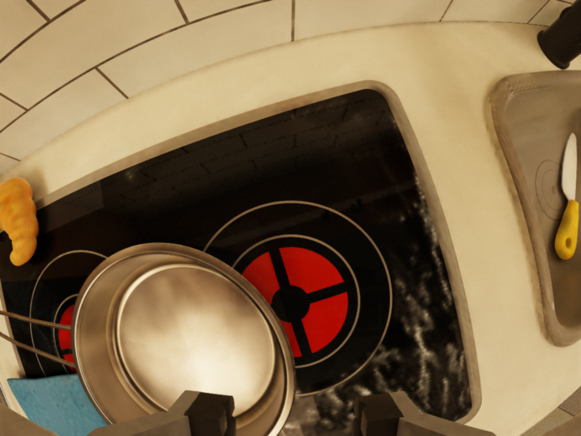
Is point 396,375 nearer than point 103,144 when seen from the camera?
Yes

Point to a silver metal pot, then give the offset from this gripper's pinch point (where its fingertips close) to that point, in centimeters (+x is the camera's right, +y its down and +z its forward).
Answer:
[134,347], offset (-7.8, 0.4, 4.5)

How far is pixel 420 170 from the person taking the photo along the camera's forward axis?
0.424 feet

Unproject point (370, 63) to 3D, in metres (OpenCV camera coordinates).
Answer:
(0.044, -0.083, 0.141)

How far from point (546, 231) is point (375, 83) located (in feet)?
0.688

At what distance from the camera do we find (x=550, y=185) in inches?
7.78

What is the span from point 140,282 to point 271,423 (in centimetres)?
8.6

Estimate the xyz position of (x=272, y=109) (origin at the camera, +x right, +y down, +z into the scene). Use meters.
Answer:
(-0.009, -0.051, 0.134)

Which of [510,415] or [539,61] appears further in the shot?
[539,61]

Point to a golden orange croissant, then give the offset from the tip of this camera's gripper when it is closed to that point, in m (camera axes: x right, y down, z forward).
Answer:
[20,227], offset (-0.149, -0.055, 0.037)

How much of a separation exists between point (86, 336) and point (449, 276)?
170 mm

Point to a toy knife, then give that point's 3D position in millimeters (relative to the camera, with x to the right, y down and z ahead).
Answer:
[565, 250], at (242, 29, 179)

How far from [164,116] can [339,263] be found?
11.5cm

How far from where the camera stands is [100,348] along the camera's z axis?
111mm

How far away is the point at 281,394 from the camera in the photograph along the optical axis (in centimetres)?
10.0

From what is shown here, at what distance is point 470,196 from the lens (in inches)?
5.19

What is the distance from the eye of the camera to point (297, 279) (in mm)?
125

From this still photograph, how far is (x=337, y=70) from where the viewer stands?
0.141 metres

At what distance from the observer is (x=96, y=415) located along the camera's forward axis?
0.368 feet

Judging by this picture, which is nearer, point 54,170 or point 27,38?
point 27,38
